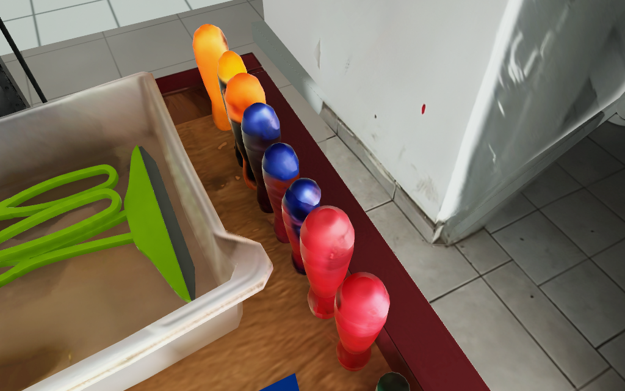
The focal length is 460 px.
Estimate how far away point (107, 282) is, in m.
0.343
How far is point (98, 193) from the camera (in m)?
0.380
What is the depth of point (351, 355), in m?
0.286
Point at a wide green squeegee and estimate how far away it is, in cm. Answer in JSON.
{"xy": [158, 238], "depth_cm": 35.9}
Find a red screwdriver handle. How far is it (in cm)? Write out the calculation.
Location: (359, 328)
Endpoints: (334, 316), (382, 327)
Apparent size = sqrt((382 - 334)^2 + (327 - 316)^2) = 49 px
Real size: about 2.6 cm
Distance from the camera = focal length * real size / apparent size = 460 * 2.6 / 49 = 24.4 cm
